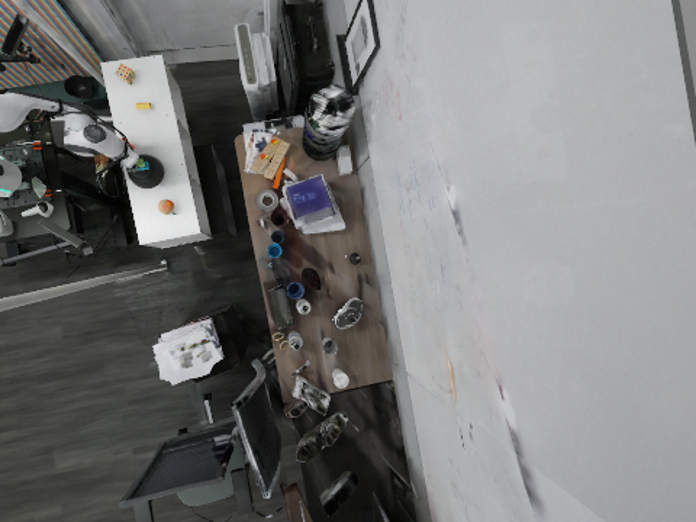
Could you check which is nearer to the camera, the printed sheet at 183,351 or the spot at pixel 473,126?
spot at pixel 473,126
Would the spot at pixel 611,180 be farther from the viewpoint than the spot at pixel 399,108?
No
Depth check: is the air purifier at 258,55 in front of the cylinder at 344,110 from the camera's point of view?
No
